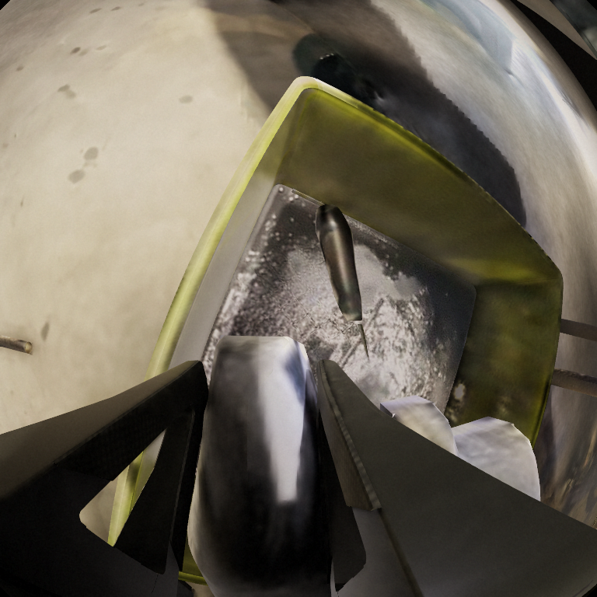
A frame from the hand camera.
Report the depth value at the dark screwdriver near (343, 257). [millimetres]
300 mm
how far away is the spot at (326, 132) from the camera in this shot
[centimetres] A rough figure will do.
21 cm
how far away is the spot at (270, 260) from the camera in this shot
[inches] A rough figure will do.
12 in
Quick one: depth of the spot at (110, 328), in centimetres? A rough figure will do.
26 cm
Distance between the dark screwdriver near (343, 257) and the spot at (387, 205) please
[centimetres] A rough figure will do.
7 cm
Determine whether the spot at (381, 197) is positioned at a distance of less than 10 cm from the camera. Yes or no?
no
